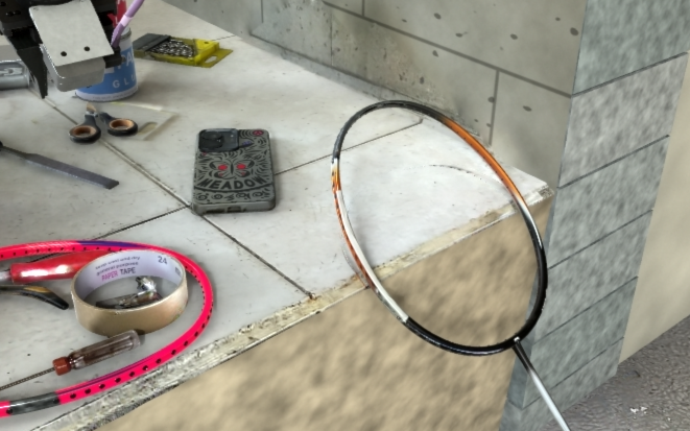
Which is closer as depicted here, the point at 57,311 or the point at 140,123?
the point at 57,311

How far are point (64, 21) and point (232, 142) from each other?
0.205 metres

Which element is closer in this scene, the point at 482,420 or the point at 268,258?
the point at 268,258

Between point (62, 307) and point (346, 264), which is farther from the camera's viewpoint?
point (346, 264)

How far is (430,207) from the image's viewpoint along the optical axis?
2.543 feet

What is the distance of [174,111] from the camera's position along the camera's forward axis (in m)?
0.962

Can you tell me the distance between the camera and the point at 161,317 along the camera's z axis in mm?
612

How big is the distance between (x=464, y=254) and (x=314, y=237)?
0.141 metres

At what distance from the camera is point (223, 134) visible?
2.886 feet

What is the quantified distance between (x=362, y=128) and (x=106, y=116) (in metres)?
0.284

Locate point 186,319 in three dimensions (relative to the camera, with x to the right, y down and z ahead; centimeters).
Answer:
(-11.9, 7.9, 62.6)

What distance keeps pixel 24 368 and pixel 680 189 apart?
0.811 m

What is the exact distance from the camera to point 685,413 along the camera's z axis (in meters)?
1.050

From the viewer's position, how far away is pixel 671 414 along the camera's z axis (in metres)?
1.048

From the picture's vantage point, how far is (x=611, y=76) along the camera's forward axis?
795mm

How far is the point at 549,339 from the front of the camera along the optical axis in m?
0.939

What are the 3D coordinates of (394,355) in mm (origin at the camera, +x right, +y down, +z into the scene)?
(46, 130, 759)
